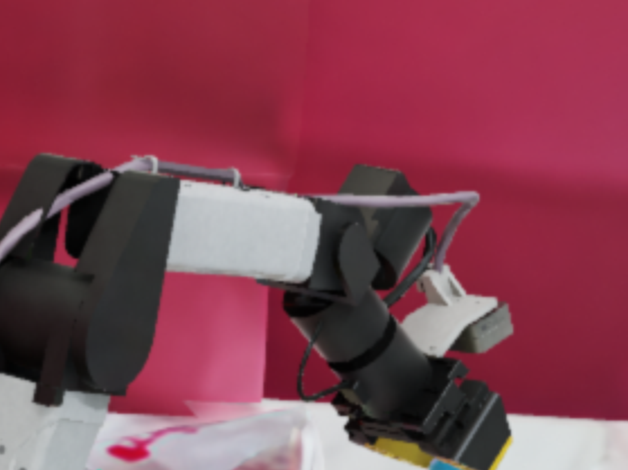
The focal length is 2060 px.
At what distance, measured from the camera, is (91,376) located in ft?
3.668

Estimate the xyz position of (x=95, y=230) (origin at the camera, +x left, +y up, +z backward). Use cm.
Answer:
(12.1, 0.3, -113.8)

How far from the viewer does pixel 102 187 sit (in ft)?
3.894

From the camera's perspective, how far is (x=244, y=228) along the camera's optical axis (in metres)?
1.258

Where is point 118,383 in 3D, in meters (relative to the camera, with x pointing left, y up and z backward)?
(0.109, -0.082, -1.140)

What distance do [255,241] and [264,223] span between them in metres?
0.013

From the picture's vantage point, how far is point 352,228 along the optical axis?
134.0 centimetres

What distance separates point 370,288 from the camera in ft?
4.625

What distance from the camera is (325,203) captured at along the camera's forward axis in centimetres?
131.9

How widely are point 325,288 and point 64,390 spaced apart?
0.268 metres

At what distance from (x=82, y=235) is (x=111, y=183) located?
0.036m

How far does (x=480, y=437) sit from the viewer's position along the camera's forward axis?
144.0 centimetres

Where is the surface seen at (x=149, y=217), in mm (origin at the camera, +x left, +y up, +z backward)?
(91, 10, -1139)

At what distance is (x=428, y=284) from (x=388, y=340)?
0.309 feet

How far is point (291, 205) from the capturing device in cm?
129.6

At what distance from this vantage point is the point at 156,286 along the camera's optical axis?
115.6 cm
